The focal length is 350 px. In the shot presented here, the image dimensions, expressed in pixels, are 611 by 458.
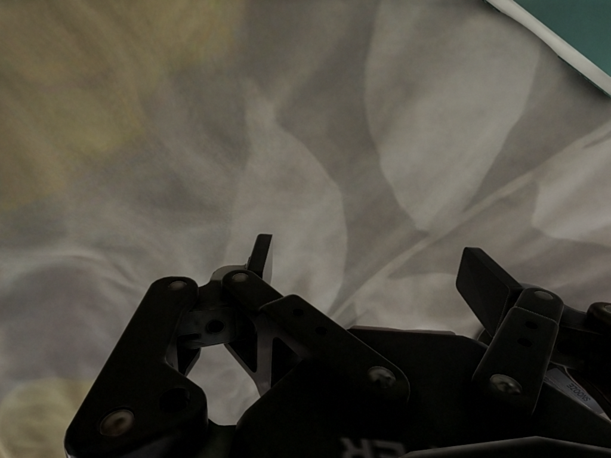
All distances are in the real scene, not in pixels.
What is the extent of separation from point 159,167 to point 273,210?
68 millimetres

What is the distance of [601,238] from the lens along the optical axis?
0.223 meters

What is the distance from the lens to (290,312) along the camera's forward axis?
0.298ft

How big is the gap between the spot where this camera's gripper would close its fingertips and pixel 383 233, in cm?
3.6

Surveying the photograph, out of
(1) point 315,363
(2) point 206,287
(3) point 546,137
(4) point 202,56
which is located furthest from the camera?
(3) point 546,137

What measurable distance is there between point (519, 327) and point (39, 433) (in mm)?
356

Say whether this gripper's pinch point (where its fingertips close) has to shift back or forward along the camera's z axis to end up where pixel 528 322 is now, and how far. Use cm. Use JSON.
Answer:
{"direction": "back", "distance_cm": 8.0}

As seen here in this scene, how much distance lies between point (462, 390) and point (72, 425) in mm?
78

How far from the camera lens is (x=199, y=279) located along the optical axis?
0.221 metres

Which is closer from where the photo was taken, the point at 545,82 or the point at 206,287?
the point at 206,287

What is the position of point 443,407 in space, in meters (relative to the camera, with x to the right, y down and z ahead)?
(0.029, 0.037, 0.074)

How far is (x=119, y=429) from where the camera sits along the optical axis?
0.203 feet

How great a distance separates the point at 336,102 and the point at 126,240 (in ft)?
0.488

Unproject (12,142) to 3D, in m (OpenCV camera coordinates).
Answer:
(-0.141, -0.042, 0.170)

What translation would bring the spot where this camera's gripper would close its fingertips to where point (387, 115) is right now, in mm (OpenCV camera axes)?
(13, -66, 2)

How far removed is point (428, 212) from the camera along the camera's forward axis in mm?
203

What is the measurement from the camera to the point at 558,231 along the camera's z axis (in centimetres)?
21.4

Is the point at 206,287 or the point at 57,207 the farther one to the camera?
the point at 57,207

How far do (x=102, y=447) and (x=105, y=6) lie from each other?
16.6cm

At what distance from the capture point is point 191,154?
18.0 centimetres

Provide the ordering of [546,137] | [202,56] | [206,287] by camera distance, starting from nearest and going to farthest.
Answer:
[206,287] → [202,56] → [546,137]

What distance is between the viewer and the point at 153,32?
0.473 ft

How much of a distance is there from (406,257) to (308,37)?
5.32 inches

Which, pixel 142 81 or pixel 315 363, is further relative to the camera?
pixel 142 81

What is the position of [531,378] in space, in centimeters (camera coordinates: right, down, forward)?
(4.8, 3.2, 7.5)

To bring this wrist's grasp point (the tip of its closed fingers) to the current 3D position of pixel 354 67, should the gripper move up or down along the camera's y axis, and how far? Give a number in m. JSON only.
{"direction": "up", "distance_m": 0.088}

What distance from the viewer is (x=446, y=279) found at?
0.224m
